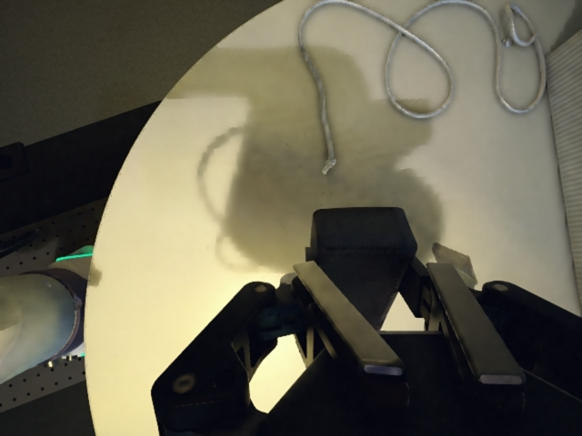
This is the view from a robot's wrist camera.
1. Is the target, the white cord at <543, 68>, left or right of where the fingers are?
right
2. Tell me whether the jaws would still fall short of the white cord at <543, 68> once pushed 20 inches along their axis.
no
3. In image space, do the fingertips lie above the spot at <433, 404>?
yes
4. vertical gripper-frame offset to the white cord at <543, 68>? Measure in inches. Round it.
6 inches up
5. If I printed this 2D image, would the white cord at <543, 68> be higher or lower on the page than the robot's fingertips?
higher
